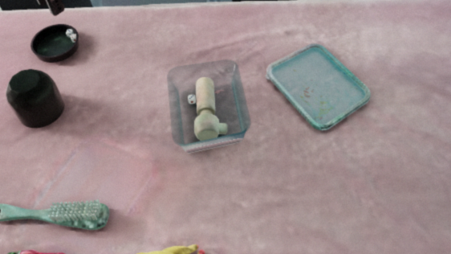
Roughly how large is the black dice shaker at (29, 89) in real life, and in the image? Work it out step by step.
Actual size ≈ 9.1 cm
Edge pixels: (18, 72), (50, 123)
Size in the image = √((50 - 18)² + (123 - 72)²) = 60 px
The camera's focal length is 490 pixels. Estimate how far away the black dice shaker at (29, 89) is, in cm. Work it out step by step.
Distance from the camera = focal length × actual size / size in the image = 490 × 9.1 / 60 = 74.3 cm
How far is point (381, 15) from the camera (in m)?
0.89
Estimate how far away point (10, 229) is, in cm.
66.4
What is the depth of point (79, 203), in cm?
65.8
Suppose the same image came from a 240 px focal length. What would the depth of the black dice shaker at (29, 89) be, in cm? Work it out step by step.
Distance from the camera = focal length × actual size / size in the image = 240 × 9.1 / 60 = 36.4 cm
